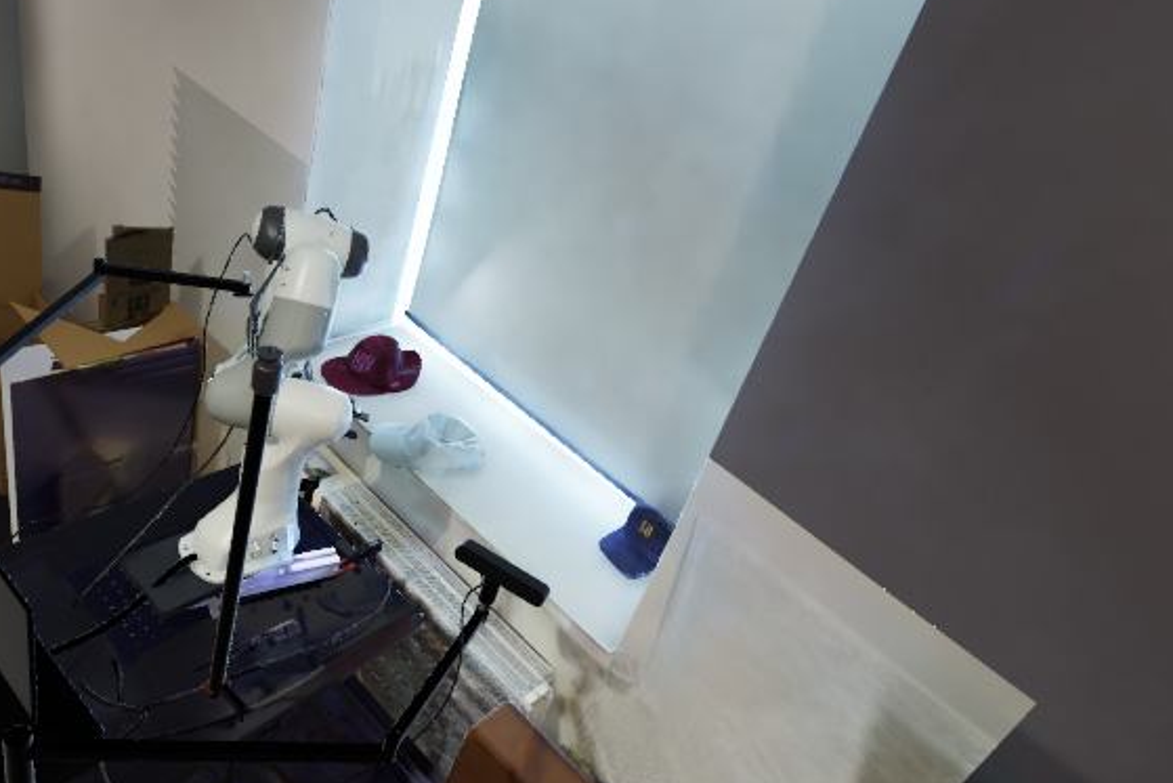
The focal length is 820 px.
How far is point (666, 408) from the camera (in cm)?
200.4
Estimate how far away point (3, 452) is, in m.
2.435
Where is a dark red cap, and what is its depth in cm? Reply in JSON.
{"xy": [378, 355], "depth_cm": 228.2}
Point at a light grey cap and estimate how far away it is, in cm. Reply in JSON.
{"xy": [460, 446], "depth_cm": 204.6}
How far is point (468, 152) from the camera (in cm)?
223.6
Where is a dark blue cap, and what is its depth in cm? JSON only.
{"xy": [649, 536], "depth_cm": 199.7}
